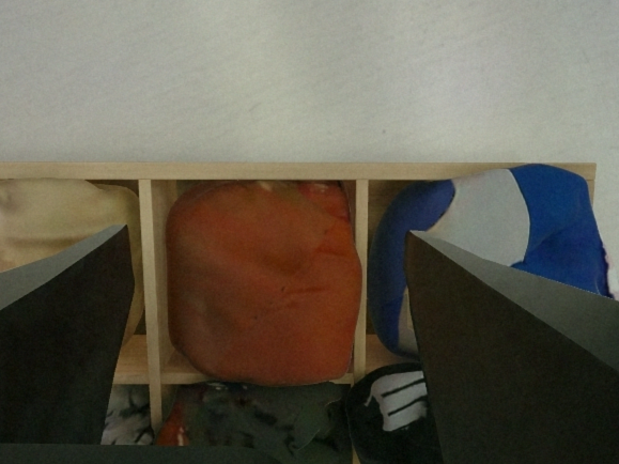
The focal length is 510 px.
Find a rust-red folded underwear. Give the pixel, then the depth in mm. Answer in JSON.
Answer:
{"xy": [287, 262], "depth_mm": 177}

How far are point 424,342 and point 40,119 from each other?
0.191m

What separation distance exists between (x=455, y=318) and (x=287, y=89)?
0.157 m

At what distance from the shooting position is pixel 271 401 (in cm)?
17.9

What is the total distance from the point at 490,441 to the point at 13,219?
0.510 ft

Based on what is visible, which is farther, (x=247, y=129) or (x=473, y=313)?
(x=247, y=129)

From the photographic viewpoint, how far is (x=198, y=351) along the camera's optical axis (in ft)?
0.603

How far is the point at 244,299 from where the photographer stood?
178 millimetres

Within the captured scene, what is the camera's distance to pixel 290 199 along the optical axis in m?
0.176

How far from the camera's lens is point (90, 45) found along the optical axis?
0.696 feet

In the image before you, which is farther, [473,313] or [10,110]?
[10,110]

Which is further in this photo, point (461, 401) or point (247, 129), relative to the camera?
point (247, 129)

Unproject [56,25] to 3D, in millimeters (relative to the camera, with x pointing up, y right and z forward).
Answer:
(87, -107, 210)

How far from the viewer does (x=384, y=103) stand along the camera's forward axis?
227 mm

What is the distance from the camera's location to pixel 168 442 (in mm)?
181

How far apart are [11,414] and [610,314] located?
7.5cm

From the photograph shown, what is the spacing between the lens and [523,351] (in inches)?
2.65

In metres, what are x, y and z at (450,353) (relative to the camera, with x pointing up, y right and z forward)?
(-0.021, 0.025, 0.092)
